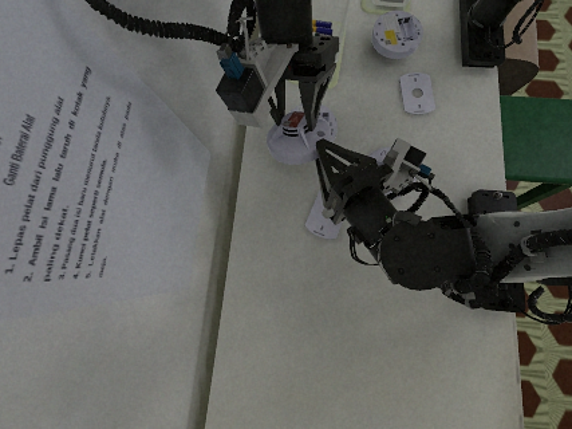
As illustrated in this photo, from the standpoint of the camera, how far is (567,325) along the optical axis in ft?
3.219

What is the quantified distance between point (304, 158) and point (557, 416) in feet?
5.200

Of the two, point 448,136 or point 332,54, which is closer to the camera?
point 332,54

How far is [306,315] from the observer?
406 mm

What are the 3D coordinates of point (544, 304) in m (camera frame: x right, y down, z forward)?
(1.194, 0.416, 1.005)

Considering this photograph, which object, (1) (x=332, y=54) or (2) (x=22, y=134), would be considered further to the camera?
(1) (x=332, y=54)

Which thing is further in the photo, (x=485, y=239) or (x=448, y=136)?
(x=448, y=136)

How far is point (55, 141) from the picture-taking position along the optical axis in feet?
0.568

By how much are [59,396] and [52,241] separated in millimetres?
117

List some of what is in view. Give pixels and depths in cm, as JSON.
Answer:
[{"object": "pale lavender base plate", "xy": [407, 83], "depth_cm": 46.3}]

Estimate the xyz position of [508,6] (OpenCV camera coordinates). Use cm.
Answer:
(40.0, -37.3, 39.6)

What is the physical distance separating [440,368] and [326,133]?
1.360ft

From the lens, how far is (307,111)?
292mm

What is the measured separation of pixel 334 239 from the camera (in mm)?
425

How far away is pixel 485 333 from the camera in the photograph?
0.372 metres

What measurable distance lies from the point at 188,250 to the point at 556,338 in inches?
61.97

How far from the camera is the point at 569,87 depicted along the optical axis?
1178 millimetres

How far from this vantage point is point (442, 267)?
0.580 feet
